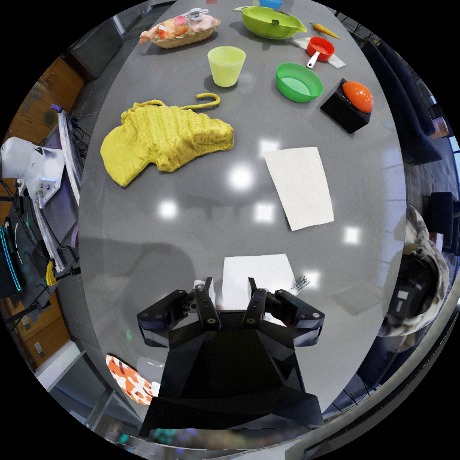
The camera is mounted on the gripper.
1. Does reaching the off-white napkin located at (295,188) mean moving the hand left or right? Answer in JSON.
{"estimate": "right"}
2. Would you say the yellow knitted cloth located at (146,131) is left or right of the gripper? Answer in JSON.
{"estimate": "left"}
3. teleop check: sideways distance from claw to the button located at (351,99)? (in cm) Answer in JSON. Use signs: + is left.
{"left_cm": -26}
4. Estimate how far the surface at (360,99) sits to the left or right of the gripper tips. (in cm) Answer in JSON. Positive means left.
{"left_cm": -28}
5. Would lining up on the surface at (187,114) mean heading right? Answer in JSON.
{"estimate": false}
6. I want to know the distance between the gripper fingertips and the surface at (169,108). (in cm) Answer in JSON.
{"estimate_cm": 34}
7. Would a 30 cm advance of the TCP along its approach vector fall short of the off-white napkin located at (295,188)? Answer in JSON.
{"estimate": false}
